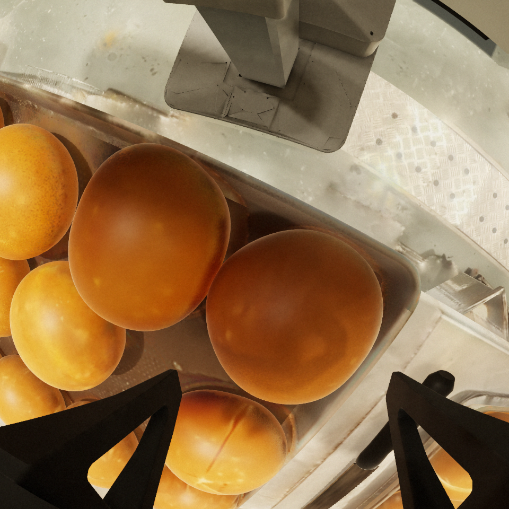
[request] Up or down in my own frame, to aim at the orange bun @ [286, 286]?
[A] down
[B] up
[reply] [B] up
[request] Relative to the gripper's current aim, how far over and up or down is the surface at [22, 97]?
[A] left by 8 in, up by 6 in
[B] right by 8 in, up by 6 in
[C] left by 8 in, down by 6 in
[D] right by 8 in, down by 6 in
[reply] [A] left by 8 in, up by 6 in
[request] If the end effector wanted to touch the surface at [270, 336], how should it shift along each of its own axes (inches)?
[reply] Left by 0 in, up by 0 in, forward by 1 in.
[request] Would moving the gripper 3 in in its pointing direction leave it still before the orange bun @ [286, 286]?
[A] Yes
[B] No
[reply] [B] No
[request] Give me the depth of the surface at [22, 97].
[A] 47 in
[B] 23 in
[C] 6 in
[D] 12 in
[reply] [C] 6 in
